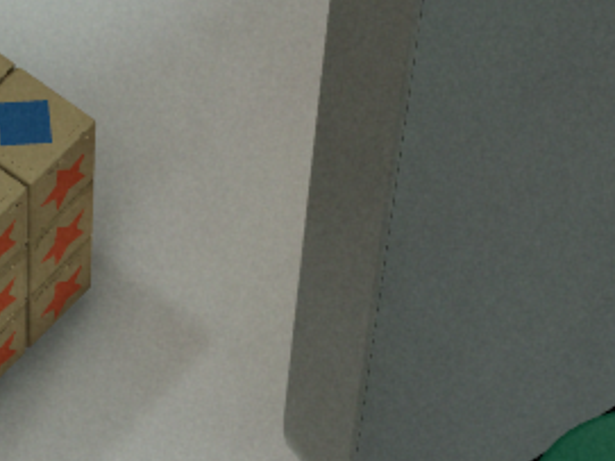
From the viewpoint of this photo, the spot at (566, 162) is 57.6 centimeters away.
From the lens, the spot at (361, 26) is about 52.2 centimeters away.
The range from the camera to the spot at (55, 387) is 68.9 centimeters.
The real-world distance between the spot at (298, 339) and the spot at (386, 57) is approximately 9.2 centimeters.
